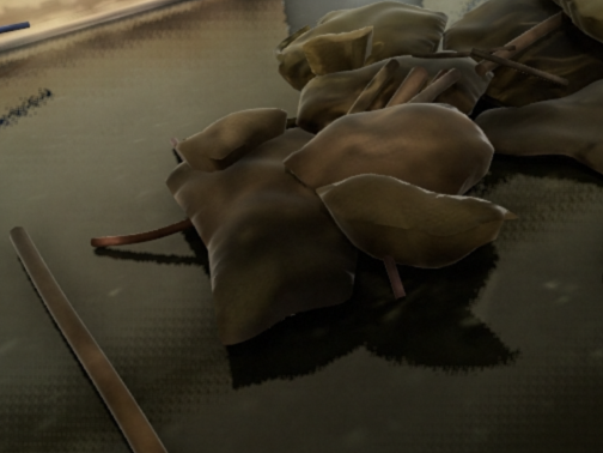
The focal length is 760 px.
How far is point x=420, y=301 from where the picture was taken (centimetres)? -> Point x=420, y=301 sits 14.8 cm from the camera.
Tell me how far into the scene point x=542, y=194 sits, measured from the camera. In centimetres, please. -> From the lens, point x=542, y=194 is about 17.7 cm away.
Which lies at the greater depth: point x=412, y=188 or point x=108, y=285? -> Between point x=412, y=188 and point x=108, y=285, the greater distance from the camera belongs to point x=108, y=285.
